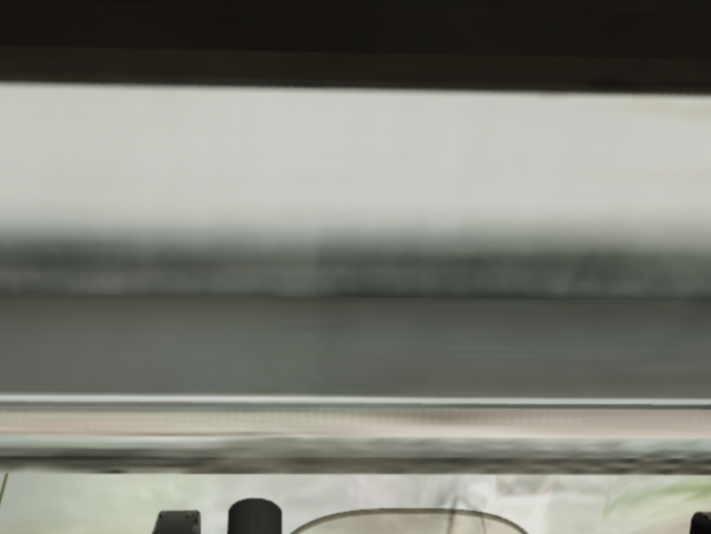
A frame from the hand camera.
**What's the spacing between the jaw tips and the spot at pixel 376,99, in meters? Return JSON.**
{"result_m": 0.174}

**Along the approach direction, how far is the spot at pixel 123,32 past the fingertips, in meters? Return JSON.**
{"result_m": 0.279}

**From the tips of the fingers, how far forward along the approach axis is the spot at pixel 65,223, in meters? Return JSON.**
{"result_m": 0.171}

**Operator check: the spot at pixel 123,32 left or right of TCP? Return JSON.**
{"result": "left"}

